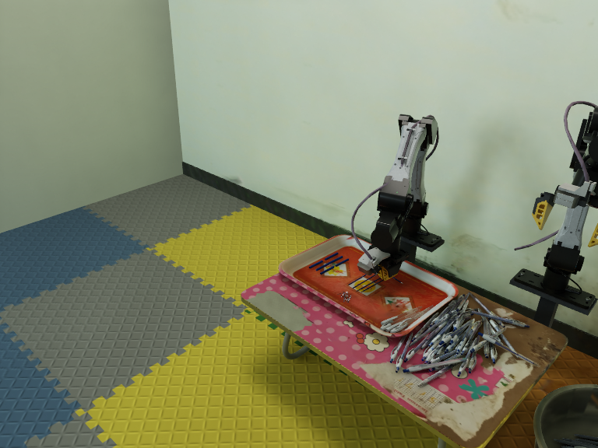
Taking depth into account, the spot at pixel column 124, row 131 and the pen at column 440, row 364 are 1.93 m apart.
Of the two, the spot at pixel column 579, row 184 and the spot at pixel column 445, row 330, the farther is the spot at pixel column 445, row 330.
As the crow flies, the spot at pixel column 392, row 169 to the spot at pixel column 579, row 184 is 0.44 m.
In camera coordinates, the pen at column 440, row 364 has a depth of 1.15 m.
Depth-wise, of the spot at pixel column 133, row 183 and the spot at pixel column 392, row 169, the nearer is the spot at pixel column 392, row 169.
